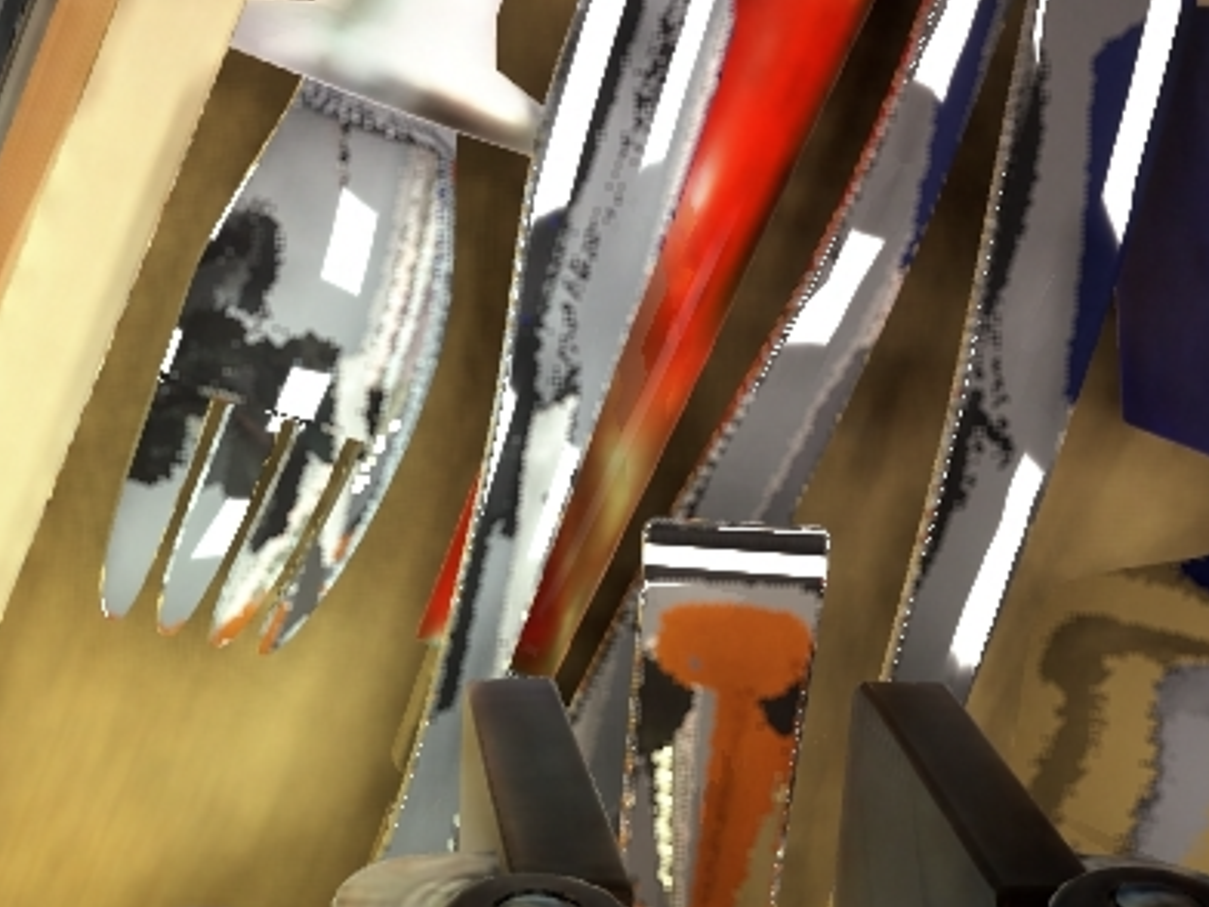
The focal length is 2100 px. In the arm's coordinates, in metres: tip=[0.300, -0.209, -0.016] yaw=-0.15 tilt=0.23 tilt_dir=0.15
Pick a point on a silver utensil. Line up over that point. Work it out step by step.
Silver utensil: at (1102, 115)
Spot straight below the gripper: (660, 780)
Error right in the picture ≈ 0.040 m
Error up in the picture ≈ 0.054 m
Picture right, in the arm's axes = (cos(yaw), sin(yaw)) = (cos(-0.15), sin(-0.15)) = (0.989, -0.149)
Picture up, in the arm's axes = (-sin(yaw), cos(yaw)) = (0.149, 0.989)
Move = error right × picture right + error up × picture up = 0.040 × (0.989, -0.149) + 0.054 × (0.149, 0.989) = (0.048, 0.047) m
Goal = tip + move = (0.300, -0.209) + (0.048, 0.047) = (0.348, -0.162) m
Length of the move = √(0.048² + 0.047²) = 0.067 m
Lined up already (within 0.02 m)? 0.067 ≥ 0.02, so no
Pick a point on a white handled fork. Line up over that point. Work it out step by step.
White handled fork: at (285, 340)
Spot straight below the gripper: (660, 780)
Error right in the picture ≈ -0.029 m
Error up in the picture ≈ 0.035 m
Picture right, in the arm's axes = (cos(yaw), sin(yaw)) = (cos(-0.15), sin(-0.15)) = (0.989, -0.149)
Picture up, in the arm's axes = (-sin(yaw), cos(yaw)) = (0.149, 0.989)
Move = error right × picture right + error up × picture up = -0.029 × (0.989, -0.149) + 0.035 × (0.149, 0.989) = (-0.023, 0.039) m
Goal = tip + move = (0.300, -0.209) + (-0.023, 0.039) = (0.277, -0.170) m
Length of the move = √((-0.023)² + 0.039²) = 0.045 m
Lined up already (within 0.02 m)? 0.045 ≥ 0.02, so no
